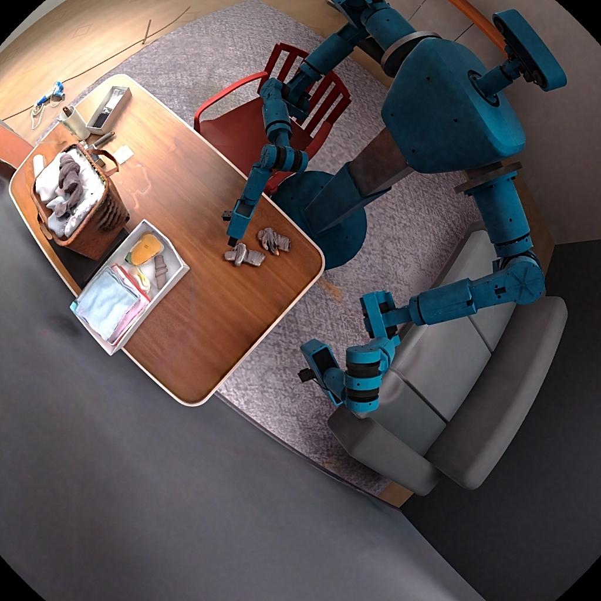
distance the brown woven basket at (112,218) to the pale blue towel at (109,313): 10.8 in
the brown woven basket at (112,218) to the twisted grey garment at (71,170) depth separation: 6.2 in
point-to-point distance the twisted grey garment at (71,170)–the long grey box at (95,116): 20.3 in
